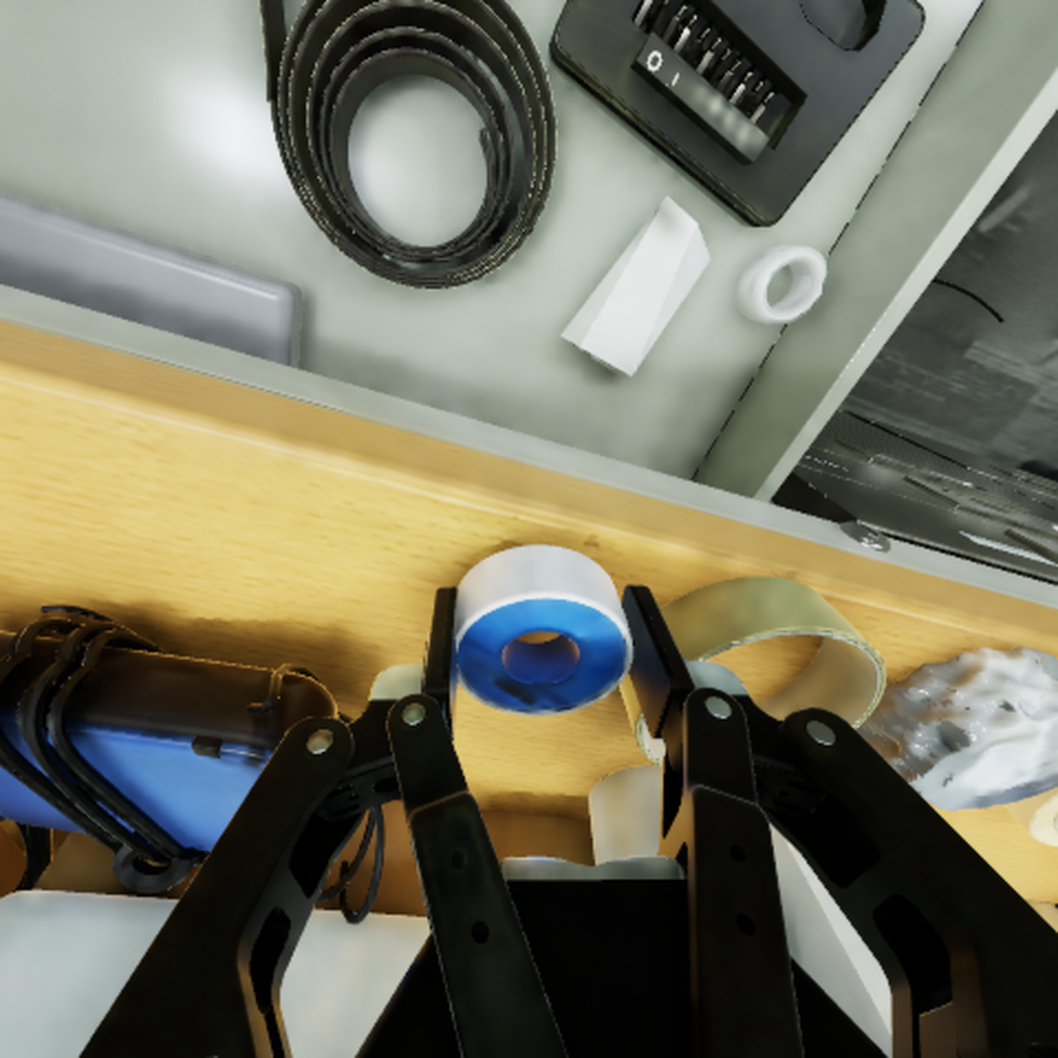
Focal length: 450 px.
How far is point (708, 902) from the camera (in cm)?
6.4
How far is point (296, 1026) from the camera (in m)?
0.143
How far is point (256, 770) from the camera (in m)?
0.130
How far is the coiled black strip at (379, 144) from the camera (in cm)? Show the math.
Physical size ≈ 12.2 cm
Edge pixels: (275, 144), (557, 144)
Apparent size = 557 - 275 = 282 px
Distance = focal length · physical size / apparent size = 450 · 12.2 / 282 = 19.5 cm
